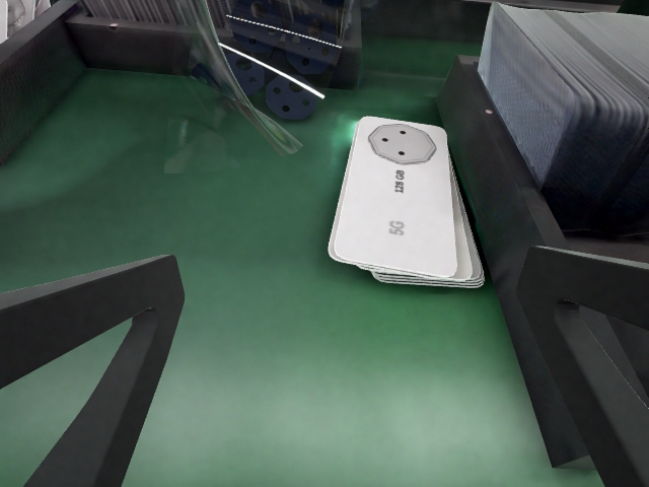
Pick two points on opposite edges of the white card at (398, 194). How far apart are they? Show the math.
Actual size ≈ 7.6 cm
Opposite edges: (346, 185), (452, 204)
Size in pixels = √((452 - 346)² + (204 - 185)²) = 108 px
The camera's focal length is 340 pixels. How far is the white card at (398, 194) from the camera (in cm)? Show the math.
Depth = focal length · actual size / size in pixels = 340 · 7.6 / 108 = 23.9 cm
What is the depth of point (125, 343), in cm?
7.5
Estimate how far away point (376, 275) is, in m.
0.221
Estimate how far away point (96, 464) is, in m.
0.061
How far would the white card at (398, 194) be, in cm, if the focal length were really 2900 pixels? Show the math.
Depth = focal length · actual size / size in pixels = 2900 · 7.6 / 108 = 204.1 cm
